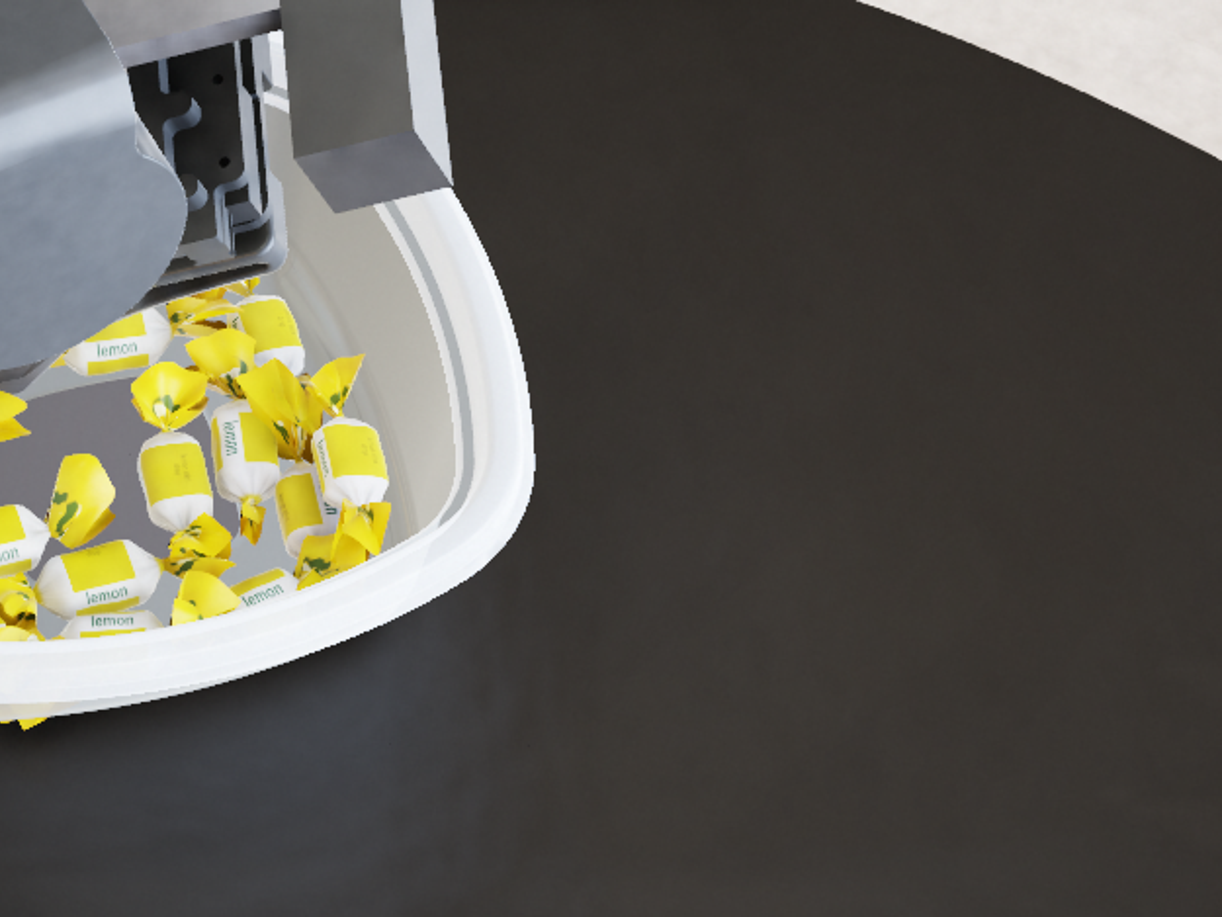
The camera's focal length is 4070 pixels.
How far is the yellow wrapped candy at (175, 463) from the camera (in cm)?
92.5
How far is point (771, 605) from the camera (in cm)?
95.5
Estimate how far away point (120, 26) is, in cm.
82.2
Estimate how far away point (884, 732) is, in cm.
93.9
